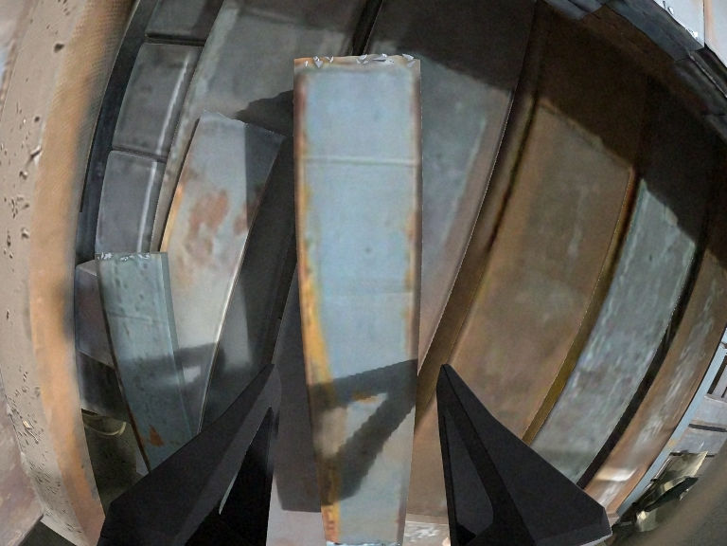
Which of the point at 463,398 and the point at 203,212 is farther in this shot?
the point at 203,212

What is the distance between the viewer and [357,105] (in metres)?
0.106

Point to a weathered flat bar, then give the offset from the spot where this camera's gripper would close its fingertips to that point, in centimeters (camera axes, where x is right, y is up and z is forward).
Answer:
(139, 328), offset (-10.7, 1.0, 2.5)

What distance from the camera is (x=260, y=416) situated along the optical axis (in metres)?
0.097

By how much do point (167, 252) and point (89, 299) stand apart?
12.0 centimetres

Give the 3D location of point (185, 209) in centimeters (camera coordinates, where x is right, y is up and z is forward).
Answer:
(-7.9, 2.8, 14.1)

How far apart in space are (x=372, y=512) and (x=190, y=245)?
154 mm

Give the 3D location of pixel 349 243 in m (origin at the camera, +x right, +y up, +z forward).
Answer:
(-0.005, 0.010, 0.117)

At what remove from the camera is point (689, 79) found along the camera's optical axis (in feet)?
0.280

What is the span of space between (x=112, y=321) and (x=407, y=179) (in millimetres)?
156

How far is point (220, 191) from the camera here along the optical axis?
0.140 metres

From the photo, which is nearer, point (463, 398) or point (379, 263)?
point (463, 398)

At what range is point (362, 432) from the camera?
13.4 cm

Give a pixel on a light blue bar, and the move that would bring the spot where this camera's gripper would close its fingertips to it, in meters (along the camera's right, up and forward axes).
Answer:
(367, 357), offset (0.003, 0.006, 0.005)

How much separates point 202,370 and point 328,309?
0.281ft

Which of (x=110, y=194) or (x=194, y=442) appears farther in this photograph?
(x=110, y=194)

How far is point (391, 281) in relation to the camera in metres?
0.120

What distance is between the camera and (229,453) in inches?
2.87

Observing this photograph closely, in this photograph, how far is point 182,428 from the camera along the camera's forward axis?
0.160 meters
